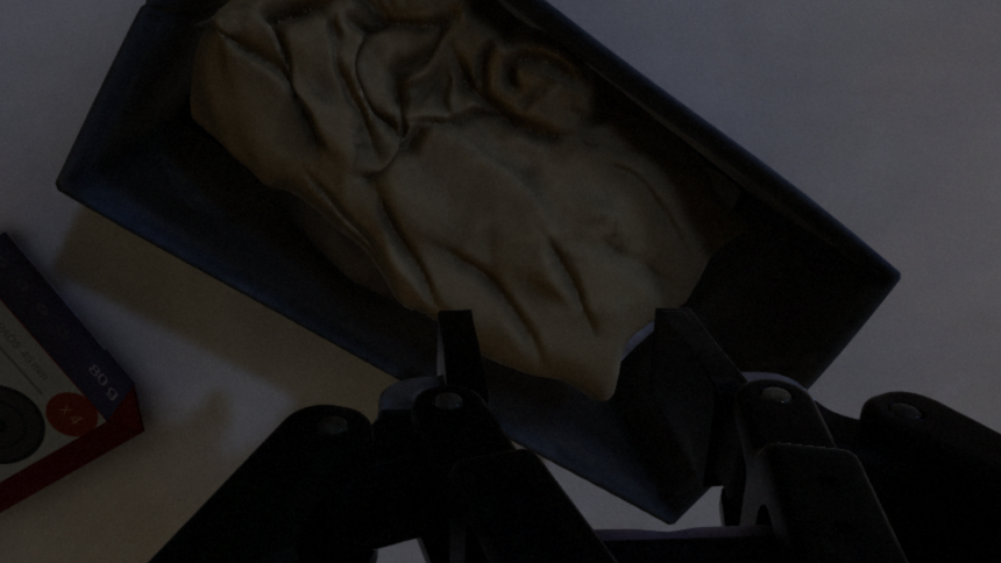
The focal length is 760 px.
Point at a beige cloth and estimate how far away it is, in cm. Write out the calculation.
Location: (580, 201)
Edges: (359, 245), (535, 27)
Size in the image = √((535 − 359)² + (245 − 27)²) = 280 px
Real size ≈ 10.1 cm
Depth = focal length × real size ÷ size in the image = 760 × 10.1 ÷ 280 = 27.4 cm
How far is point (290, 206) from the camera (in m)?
0.37
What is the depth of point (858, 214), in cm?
42.6
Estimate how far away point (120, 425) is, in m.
0.41
